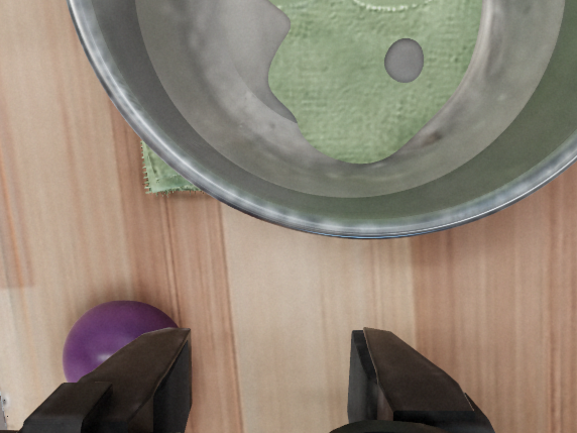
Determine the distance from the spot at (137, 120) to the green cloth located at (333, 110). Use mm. 66 millimetres.
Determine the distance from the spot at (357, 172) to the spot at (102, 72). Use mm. 75 millimetres.
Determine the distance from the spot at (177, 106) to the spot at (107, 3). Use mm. 28 millimetres.
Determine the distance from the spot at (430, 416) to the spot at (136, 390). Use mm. 52 millimetres.
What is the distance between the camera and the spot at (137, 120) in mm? 97 millimetres.
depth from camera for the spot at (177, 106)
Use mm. 125 millimetres.
